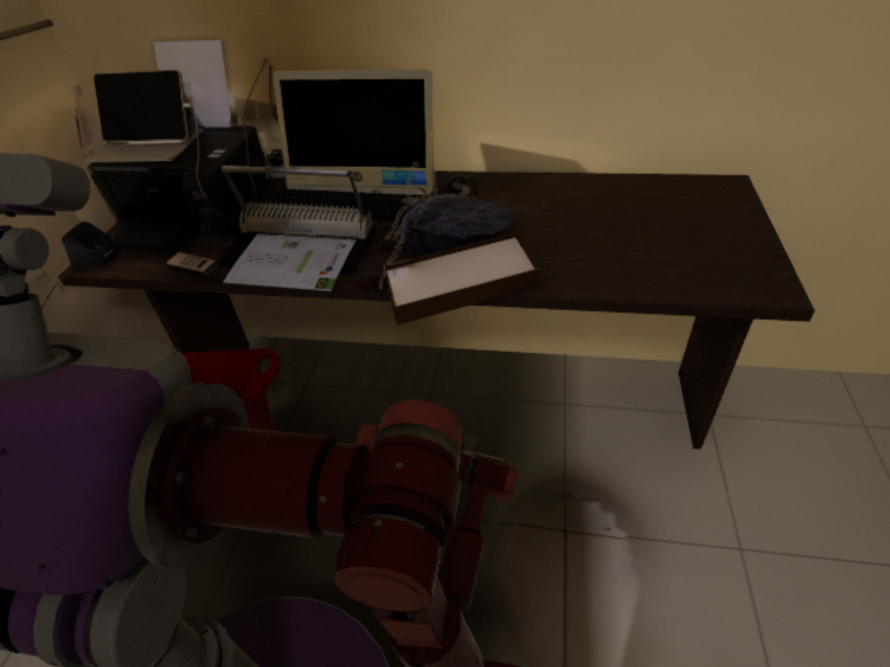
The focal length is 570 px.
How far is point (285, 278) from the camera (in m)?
1.363
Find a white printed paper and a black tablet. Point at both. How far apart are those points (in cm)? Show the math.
White printed paper: pixel (316, 274), depth: about 136.7 cm
Black tablet: pixel (155, 111), depth: about 158.3 cm
Difference in the image plane: about 69.2 cm
Depth difference = 158.3 - 136.7 = 21.6 cm
Total distance = sqrt(difference in the image plane^2 + depth difference^2) = sqrt(69.2^2 + 21.6^2) = 72.5 cm
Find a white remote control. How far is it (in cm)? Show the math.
Pixel: (178, 264)
Edge pixels: (169, 260), (214, 268)
Span in the image = sqrt((214 - 169)^2 + (268 - 260)^2) = 46 px
True span: about 11.8 cm
Distance = focal length * true span / span in the image = 570 * 11.8 / 46 = 146.2 cm
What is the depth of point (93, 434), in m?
0.477
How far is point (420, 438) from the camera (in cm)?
51.8
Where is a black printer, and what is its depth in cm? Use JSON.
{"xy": [146, 202], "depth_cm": 156.2}
